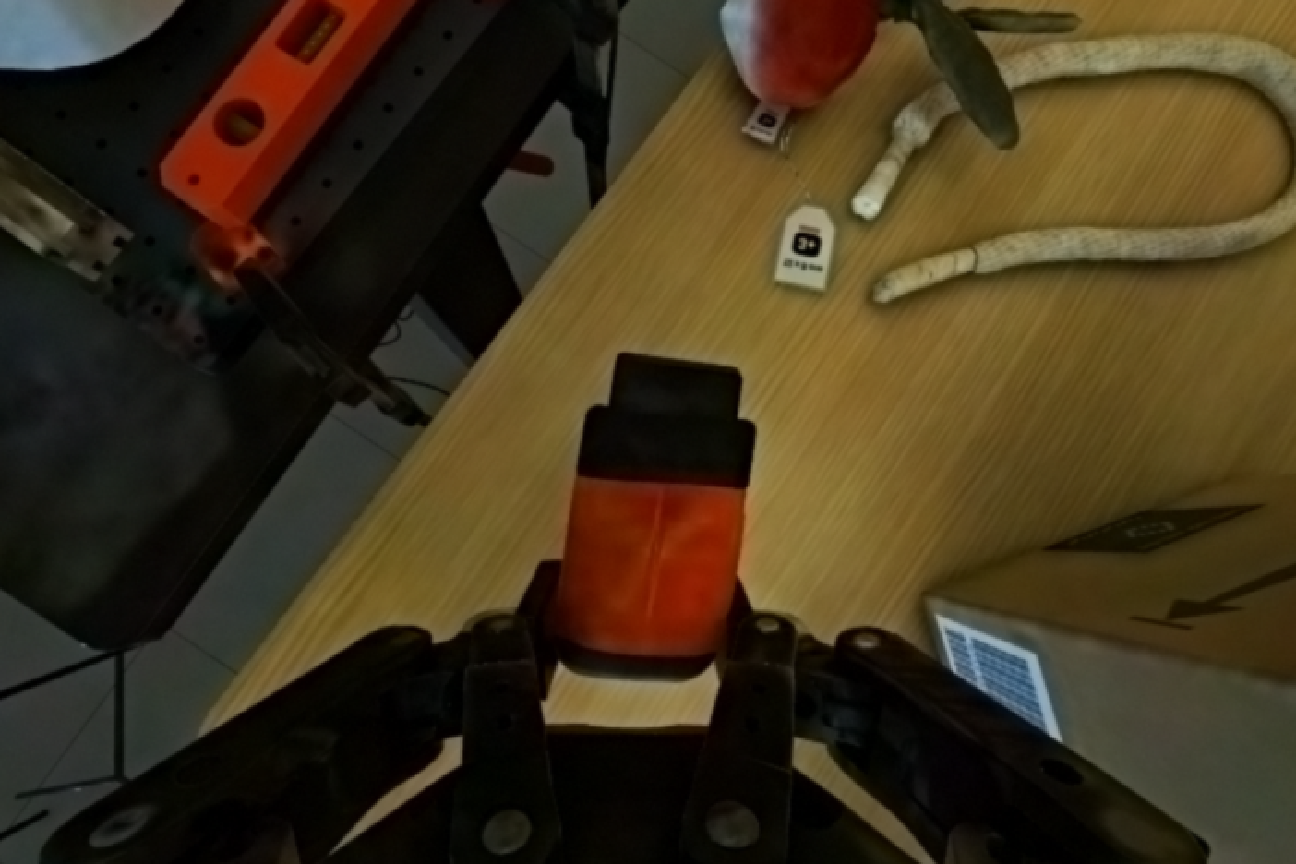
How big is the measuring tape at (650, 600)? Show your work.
True size ≈ 7.3 cm
Opposite edges: (634, 681), (677, 360)
Size in the image = √((677 − 634)² + (681 − 360)²) = 324 px
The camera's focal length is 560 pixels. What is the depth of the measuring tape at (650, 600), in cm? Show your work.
Distance from the camera = focal length × true size ÷ size in the image = 560 × 7.3 ÷ 324 = 12.6 cm
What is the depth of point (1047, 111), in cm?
35.0
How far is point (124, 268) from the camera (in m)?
0.280
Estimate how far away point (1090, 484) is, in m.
0.334
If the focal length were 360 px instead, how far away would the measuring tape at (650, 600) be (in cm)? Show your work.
Distance from the camera = focal length × true size ÷ size in the image = 360 × 7.3 ÷ 324 = 8.1 cm
